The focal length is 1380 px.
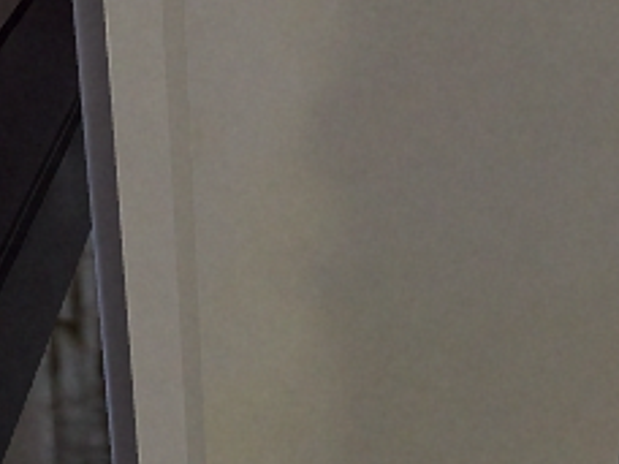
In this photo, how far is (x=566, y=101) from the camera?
0.185 ft

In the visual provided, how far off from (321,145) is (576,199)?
0.012 m

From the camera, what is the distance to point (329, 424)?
0.063 meters

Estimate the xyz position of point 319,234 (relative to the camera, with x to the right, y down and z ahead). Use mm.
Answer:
(0, 0, 58)

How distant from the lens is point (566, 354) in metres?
0.063

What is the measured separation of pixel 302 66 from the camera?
0.177 ft

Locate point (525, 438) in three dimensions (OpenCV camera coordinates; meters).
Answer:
(0.010, 0.010, 0.065)

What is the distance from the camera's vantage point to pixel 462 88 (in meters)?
0.055

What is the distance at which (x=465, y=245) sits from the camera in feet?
0.195

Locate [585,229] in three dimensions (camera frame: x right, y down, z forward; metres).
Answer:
(0.012, 0.000, 0.060)

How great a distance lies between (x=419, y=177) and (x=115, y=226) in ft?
0.041

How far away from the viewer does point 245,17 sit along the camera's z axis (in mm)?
53

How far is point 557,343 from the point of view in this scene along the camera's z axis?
0.063m

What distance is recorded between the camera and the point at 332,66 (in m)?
0.054
